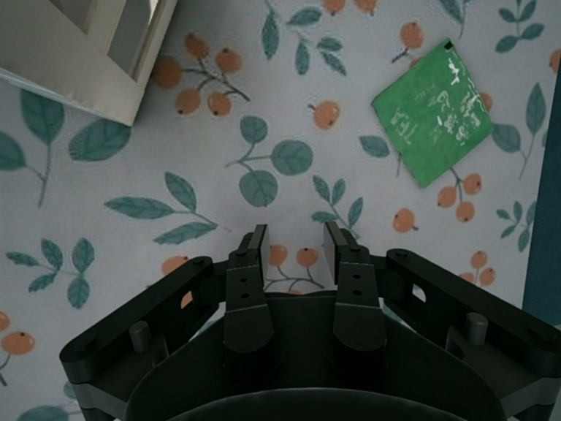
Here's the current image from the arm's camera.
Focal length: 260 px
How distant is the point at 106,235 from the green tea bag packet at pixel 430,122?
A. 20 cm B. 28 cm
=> B
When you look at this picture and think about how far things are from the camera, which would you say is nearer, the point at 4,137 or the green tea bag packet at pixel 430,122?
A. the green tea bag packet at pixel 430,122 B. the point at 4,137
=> B
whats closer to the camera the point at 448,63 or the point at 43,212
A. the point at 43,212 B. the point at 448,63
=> A
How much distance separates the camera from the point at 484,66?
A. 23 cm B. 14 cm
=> A
